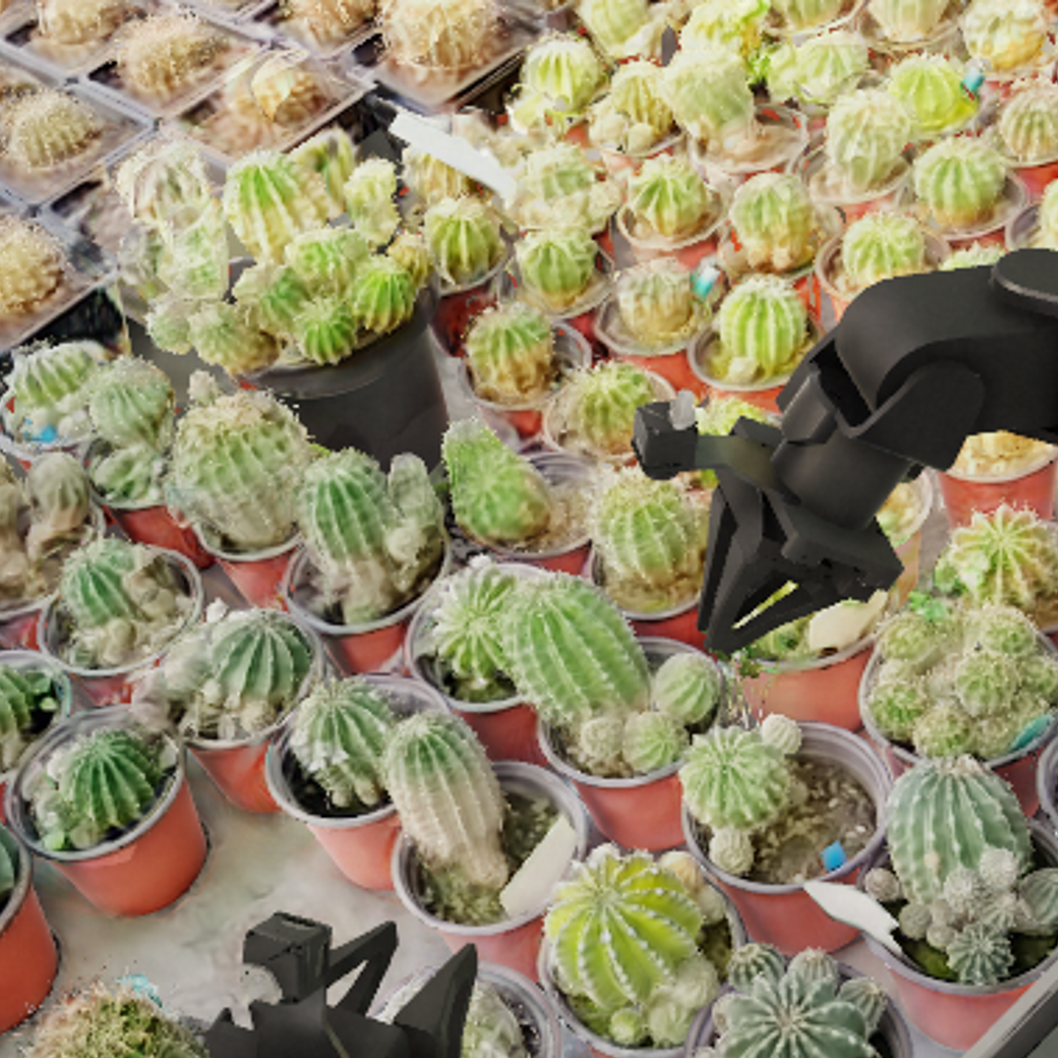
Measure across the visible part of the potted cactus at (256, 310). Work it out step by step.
Actual size ≈ 19.7 cm
Endpoints: (148, 306), (432, 318)
Size in pixels = sqrt((432 - 148)^2 + (318 - 306)^2) = 284 px
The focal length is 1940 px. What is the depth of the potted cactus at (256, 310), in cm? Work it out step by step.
Depth = focal length * actual size / size in pixels = 1940 * 19.7 / 284 = 134.6 cm
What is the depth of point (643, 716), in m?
1.12
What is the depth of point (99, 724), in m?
1.25
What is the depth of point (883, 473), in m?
0.90
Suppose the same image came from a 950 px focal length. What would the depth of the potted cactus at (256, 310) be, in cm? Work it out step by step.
Depth = focal length * actual size / size in pixels = 950 * 19.7 / 284 = 65.9 cm
